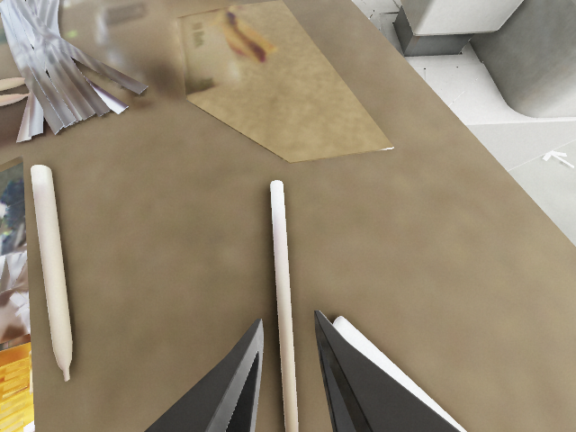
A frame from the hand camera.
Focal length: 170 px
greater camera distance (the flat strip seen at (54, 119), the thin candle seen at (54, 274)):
the flat strip
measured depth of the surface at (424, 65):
14 in
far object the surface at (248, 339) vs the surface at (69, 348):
the surface at (69, 348)
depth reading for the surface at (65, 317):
5 in
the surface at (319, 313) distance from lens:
4 in
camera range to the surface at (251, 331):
3 in
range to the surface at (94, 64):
9 in
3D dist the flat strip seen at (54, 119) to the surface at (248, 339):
13 in
